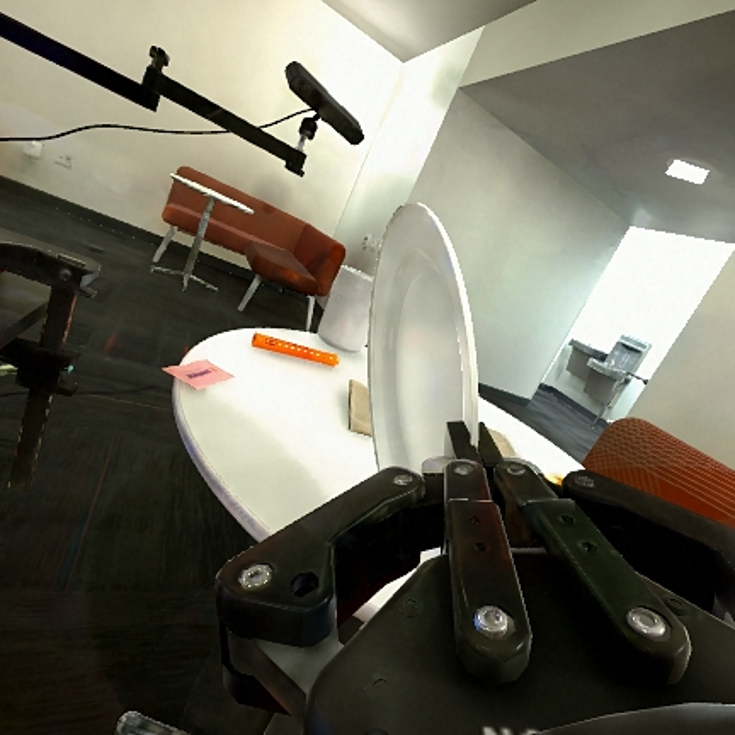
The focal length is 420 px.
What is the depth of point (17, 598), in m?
0.847
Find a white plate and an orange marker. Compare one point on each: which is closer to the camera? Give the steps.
White plate: pixel (441, 346), depth ≈ 21.0 cm
Orange marker: pixel (313, 356), depth ≈ 56.8 cm
Compare the depths: 21.0 < 56.8
Closer: white plate
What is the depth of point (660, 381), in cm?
139.3
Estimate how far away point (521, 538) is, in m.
0.106
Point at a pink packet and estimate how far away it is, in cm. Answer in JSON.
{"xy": [193, 375], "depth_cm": 38.9}
